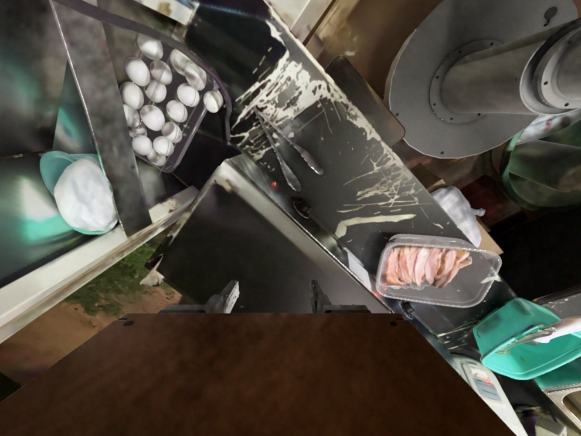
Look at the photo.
Question: What's the camera depth reading for the white plastic bag seen at (85,196)?
1. 328 millimetres
2. 645 millimetres
3. 167 millimetres
4. 85 millimetres
Answer: 1.

Question: What's the camera depth reading for the raw meat strip seen at (447,260)?
1. 201 millimetres
2. 321 millimetres
3. 511 millimetres
4. 126 millimetres
Answer: 3.

Question: What's the camera depth reading for the spot at (398,388)?
1. 73 millimetres
2. 124 millimetres
3. 43 millimetres
Answer: 1.

